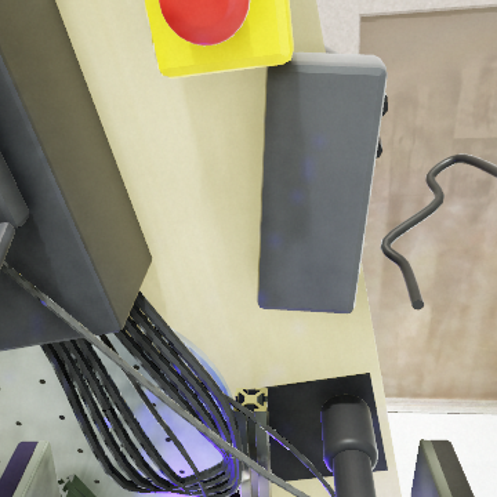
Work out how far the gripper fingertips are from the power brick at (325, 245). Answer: About 20.7 cm.
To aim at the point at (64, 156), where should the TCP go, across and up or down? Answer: I'd say 9.3 cm left and 2.2 cm up.
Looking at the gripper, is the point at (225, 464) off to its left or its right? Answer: The point at (225, 464)? left.
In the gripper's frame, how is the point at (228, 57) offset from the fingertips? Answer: Move 0.8 cm left, 7.1 cm up and 17.0 cm forward.
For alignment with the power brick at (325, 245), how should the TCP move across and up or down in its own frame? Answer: Go 4.8 cm right and 4.1 cm down.
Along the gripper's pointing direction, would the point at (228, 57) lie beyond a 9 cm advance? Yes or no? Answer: yes
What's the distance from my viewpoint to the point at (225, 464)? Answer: 43.4 cm.
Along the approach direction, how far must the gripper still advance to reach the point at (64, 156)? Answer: Approximately 17.0 cm.
